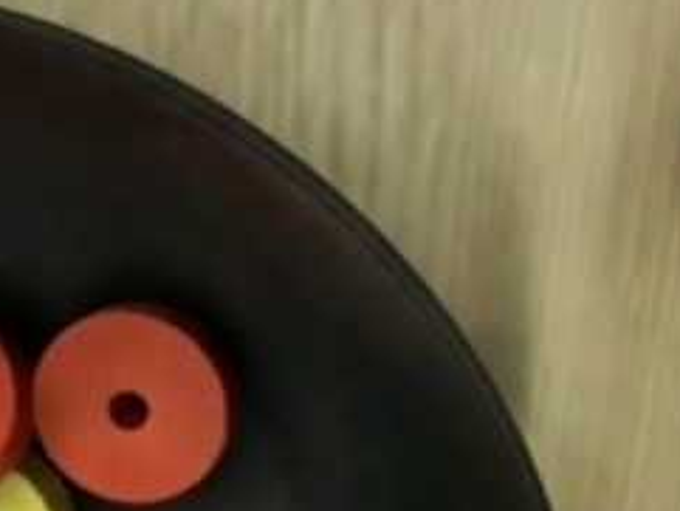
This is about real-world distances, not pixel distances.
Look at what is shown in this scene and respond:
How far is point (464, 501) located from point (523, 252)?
0.054 metres

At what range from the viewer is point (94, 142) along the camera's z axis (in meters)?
0.120

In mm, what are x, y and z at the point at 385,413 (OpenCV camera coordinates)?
(8, 27, 132)

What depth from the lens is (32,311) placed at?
0.151 meters

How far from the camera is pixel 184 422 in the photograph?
13.8cm

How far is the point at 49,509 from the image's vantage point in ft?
0.468

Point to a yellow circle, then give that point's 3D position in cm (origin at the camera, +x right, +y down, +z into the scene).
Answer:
(38, 501), at (-5.5, 4.6, 14.2)

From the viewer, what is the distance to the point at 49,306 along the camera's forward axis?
0.151m

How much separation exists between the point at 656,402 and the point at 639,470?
14 mm

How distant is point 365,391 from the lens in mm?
134

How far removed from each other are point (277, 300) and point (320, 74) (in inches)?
1.71

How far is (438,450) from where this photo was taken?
0.118m

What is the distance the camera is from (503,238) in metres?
0.150

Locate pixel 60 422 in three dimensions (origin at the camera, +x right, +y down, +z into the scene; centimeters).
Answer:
(-5.0, 3.0, 14.0)
